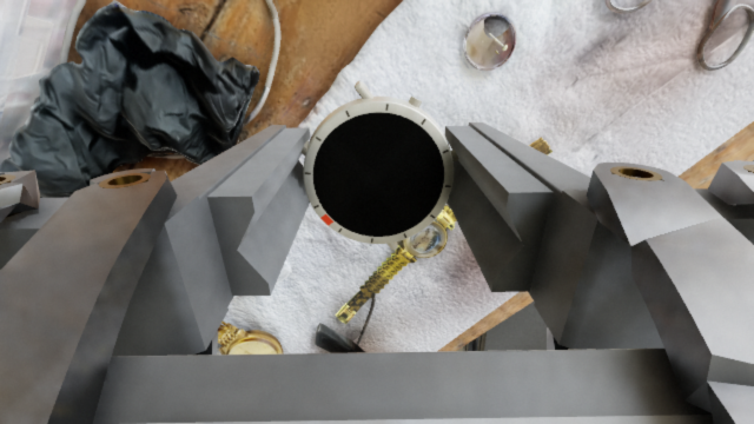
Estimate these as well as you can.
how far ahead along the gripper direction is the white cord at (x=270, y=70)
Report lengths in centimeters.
9.1

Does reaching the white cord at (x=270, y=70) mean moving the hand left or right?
left

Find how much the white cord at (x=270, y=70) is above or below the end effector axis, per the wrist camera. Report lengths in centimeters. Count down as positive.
-2.3

